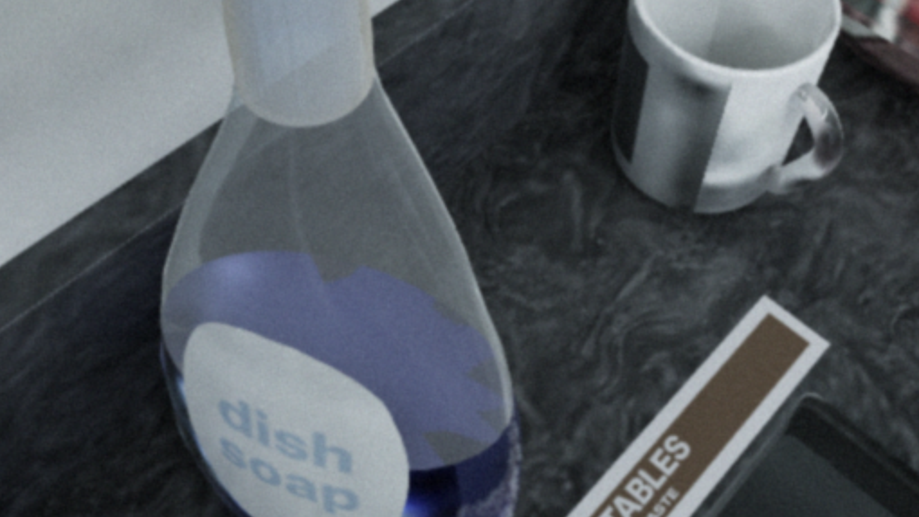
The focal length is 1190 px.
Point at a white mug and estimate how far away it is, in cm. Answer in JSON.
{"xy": [710, 112], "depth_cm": 45.8}
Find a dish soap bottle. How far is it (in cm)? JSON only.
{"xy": [363, 267], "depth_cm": 26.5}
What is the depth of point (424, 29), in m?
0.431
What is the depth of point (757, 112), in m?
0.458
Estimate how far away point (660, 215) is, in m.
0.514
